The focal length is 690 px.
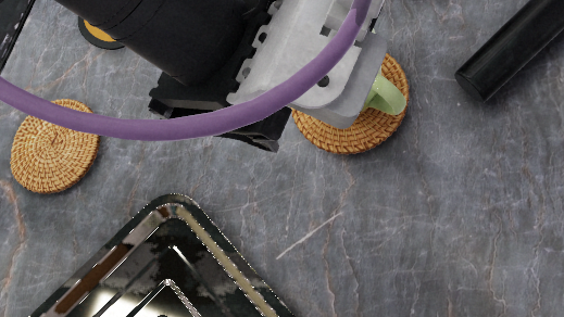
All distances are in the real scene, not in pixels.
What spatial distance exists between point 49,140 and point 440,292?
0.409 m

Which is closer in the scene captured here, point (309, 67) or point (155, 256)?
point (309, 67)

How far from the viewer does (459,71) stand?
576mm

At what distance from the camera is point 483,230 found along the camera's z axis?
0.559 metres

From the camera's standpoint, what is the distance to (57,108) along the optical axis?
0.215 m

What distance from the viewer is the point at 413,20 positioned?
0.638m

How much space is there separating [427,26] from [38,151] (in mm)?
400

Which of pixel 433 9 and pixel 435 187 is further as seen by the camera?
pixel 433 9

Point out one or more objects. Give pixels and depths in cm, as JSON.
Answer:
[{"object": "black cylinder", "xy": [544, 20], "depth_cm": 56.2}]

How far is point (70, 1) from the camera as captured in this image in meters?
0.325

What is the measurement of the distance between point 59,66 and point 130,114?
0.111m

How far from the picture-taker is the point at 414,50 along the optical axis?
2.059 ft

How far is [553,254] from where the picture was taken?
0.538m

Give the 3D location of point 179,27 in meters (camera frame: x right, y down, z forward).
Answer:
(-0.050, -0.064, 0.341)

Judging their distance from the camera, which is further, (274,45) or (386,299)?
(386,299)

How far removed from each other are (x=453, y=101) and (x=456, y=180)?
0.238 feet

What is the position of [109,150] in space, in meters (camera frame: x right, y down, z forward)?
(-0.170, -0.008, 0.686)

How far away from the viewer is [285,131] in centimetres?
63.8
